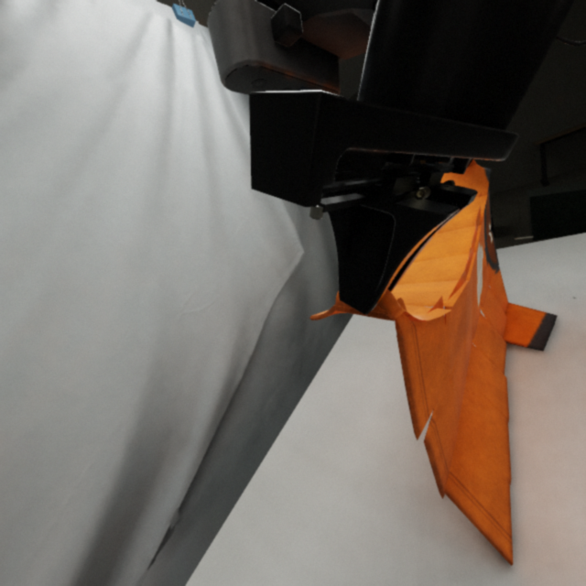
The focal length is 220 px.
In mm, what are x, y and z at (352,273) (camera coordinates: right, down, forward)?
(35, -11, 127)

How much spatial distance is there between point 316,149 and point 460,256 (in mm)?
316

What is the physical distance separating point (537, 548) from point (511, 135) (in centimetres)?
33.1

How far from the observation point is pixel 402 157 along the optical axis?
76 millimetres

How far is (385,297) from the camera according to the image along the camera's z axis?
12.7cm

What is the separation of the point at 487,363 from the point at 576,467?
126mm

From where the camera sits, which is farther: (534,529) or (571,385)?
(571,385)

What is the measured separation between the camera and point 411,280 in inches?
10.78

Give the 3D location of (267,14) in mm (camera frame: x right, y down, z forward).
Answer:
(-10, -112, 89)

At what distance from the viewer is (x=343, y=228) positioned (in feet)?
0.360

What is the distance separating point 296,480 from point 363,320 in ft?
1.421

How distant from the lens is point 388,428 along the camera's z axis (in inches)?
13.21

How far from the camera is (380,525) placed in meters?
0.243

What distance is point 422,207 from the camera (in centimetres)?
8.0

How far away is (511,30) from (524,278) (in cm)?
69.6

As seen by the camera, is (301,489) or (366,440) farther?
(366,440)

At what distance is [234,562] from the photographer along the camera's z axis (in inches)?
10.31

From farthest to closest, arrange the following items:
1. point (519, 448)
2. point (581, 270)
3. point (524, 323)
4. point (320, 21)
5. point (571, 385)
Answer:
point (581, 270) > point (524, 323) > point (571, 385) > point (519, 448) > point (320, 21)

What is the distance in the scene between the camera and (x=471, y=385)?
0.936ft

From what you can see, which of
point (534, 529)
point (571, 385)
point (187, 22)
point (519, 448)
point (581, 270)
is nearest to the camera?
point (534, 529)

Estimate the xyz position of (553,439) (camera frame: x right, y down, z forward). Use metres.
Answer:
(0.298, 0.167, 0.252)

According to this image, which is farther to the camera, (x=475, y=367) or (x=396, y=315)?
(x=475, y=367)

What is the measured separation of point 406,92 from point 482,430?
0.339m
